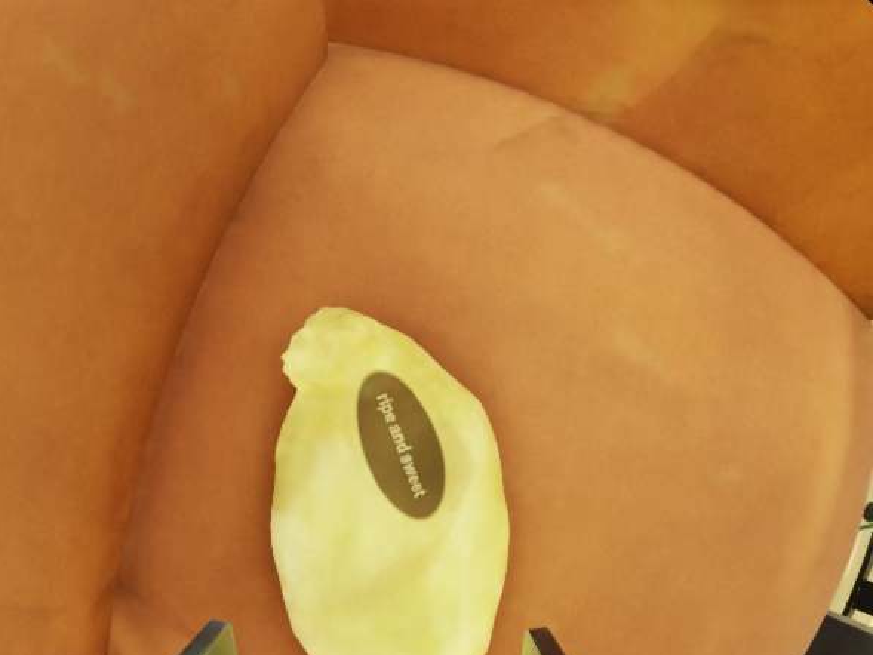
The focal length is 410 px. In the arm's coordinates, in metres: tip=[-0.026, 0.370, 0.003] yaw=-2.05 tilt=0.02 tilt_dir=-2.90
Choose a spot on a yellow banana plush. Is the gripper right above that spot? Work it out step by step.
Yellow banana plush: at (377, 597)
Spot straight below the gripper: (380, 620)
Error right in the picture ~ -0.001 m
Error up in the picture ~ 0.010 m
Picture right, in the arm's axes = (cos(yaw), sin(yaw)) = (cos(-2.05), sin(-2.05)) = (-0.461, -0.887)
Picture up, in the arm's axes = (-sin(yaw), cos(yaw)) = (0.887, -0.461)
Move = error right * picture right + error up * picture up = -0.001 * (-0.461, -0.887) + 0.010 * (0.887, -0.461) = (0.009, -0.004) m
Goal = tip + move = (-0.026, 0.370) + (0.009, -0.004) = (-0.017, 0.366) m
Distance to move = sqrt(0.009**2 + (-0.004)**2) = 0.010 m
Lined up (within 0.02 m)? 0.010 < 0.02, so yes
